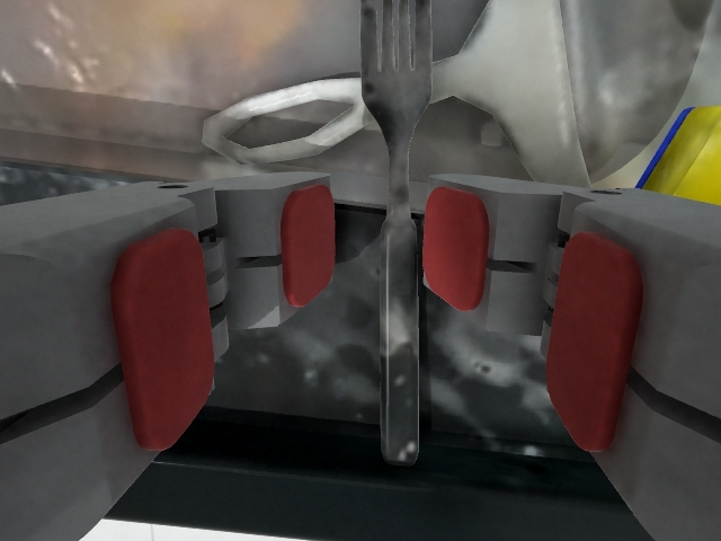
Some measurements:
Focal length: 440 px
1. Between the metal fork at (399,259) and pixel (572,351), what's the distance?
3.3 inches.
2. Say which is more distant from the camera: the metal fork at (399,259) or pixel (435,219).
The metal fork at (399,259).
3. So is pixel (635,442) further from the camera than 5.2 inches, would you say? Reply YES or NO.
NO.
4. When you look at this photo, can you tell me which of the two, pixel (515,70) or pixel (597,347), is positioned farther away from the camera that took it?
Pixel (515,70).
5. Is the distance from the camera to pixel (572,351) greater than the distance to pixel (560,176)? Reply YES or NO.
NO.
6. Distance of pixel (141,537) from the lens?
47.3 inches.
